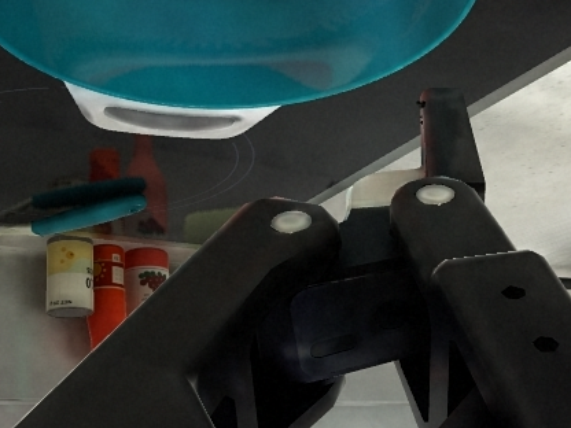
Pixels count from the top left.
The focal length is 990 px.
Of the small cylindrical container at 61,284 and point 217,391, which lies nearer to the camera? I'd say point 217,391.
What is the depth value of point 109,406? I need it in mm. Looks like 93 millimetres.
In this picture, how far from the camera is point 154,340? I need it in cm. Close to 10.2 centimetres.
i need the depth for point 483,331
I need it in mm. It's roughly 93 millimetres from the lens.
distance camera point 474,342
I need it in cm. It's about 9.3 centimetres away.
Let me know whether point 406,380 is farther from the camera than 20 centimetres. No
